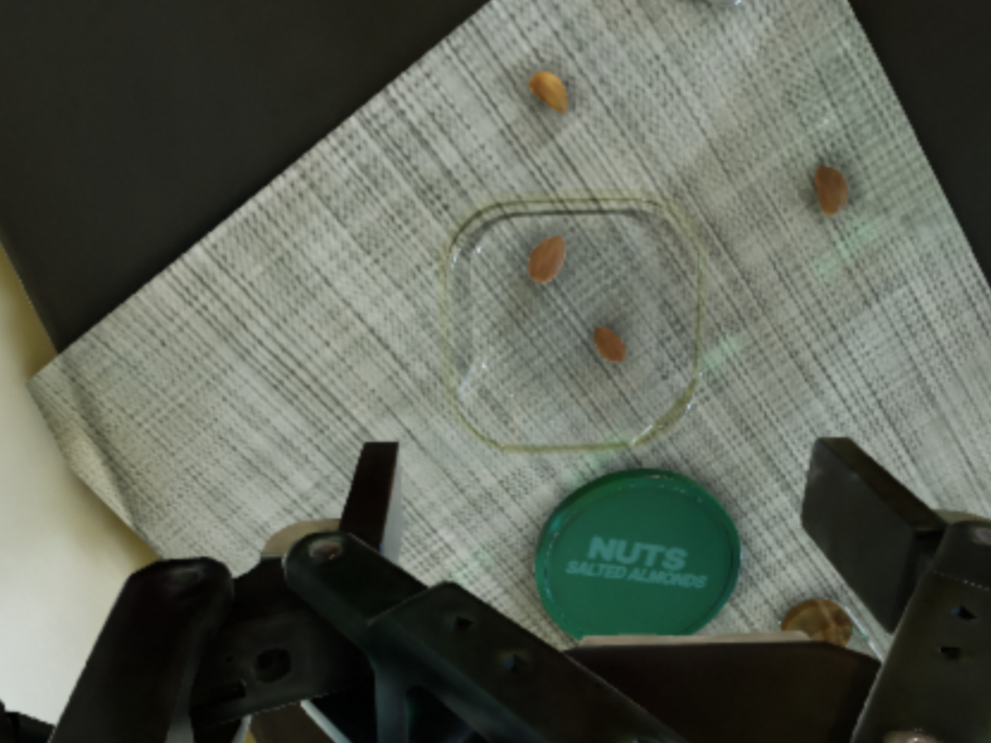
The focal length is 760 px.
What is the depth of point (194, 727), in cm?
10.6
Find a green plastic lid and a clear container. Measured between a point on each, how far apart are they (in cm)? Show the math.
Green plastic lid: pixel (674, 553), depth ≈ 32.0 cm
Clear container: pixel (502, 364), depth ≈ 29.2 cm
Offset in the image plane ≈ 10.6 cm
Depth offset = 32.0 − 29.2 = 2.8 cm
Total distance = √(offset in the image plane² + depth offset²) = √(10.6² + 2.8²) = 11.0 cm
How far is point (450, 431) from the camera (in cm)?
30.4
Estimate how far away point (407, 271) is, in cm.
28.0
